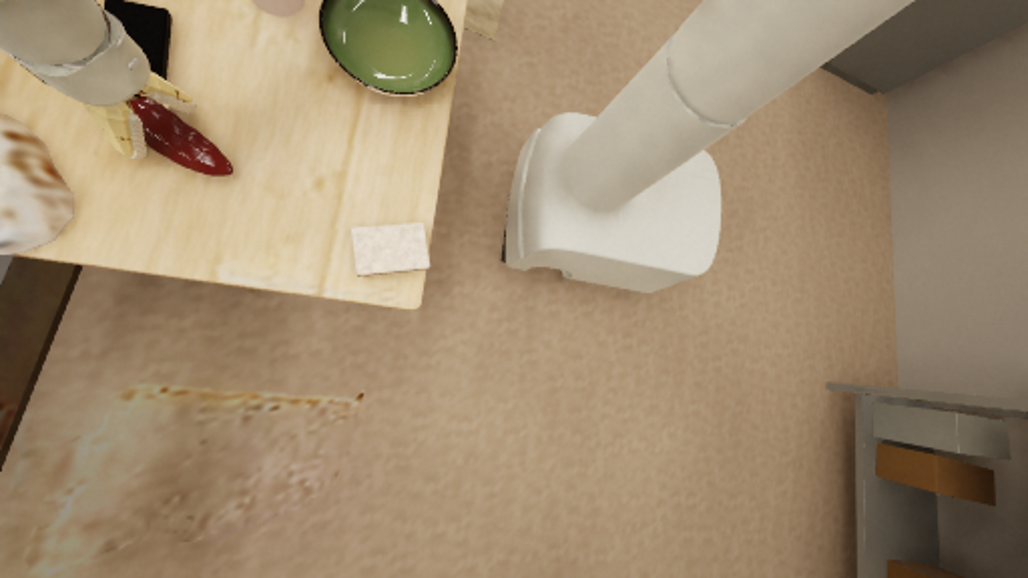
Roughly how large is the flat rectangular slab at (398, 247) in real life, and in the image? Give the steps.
Physical size ≈ 10.5 cm
Edges: (353, 252), (427, 244)
Size in pixels = √((427 − 353)² + (252 − 244)²) = 74 px
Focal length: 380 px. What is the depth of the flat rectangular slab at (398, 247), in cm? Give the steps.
Depth = focal length × physical size ÷ size in pixels = 380 × 10.5 ÷ 74 = 53.9 cm
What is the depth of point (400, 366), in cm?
95.9
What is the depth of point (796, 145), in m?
1.57
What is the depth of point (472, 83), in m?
1.13
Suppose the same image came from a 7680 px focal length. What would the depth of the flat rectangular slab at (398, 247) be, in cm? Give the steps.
Depth = focal length × physical size ÷ size in pixels = 7680 × 10.5 ÷ 74 = 1089.7 cm
